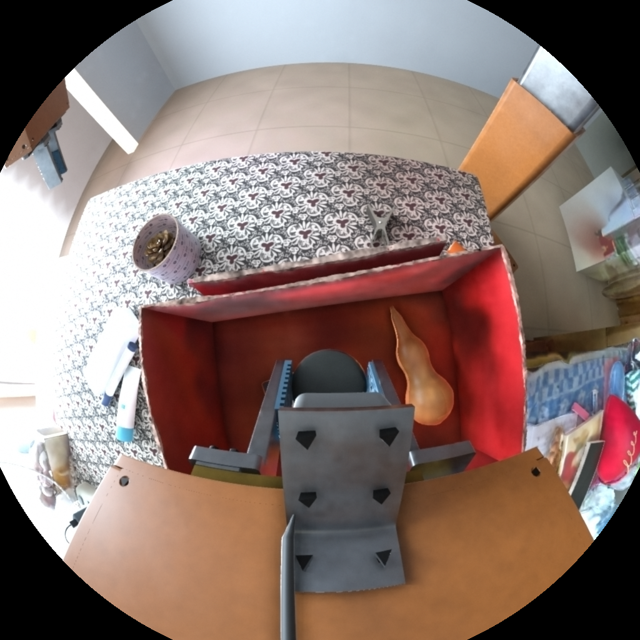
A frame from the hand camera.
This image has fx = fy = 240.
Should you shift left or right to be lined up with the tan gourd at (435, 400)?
right

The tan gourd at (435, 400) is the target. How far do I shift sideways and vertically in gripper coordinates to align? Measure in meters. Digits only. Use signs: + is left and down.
[-0.103, 0.061]

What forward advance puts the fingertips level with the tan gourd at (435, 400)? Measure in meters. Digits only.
0.036

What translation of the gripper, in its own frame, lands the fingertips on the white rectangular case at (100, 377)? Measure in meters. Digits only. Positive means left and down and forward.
[0.326, 0.086, 0.073]

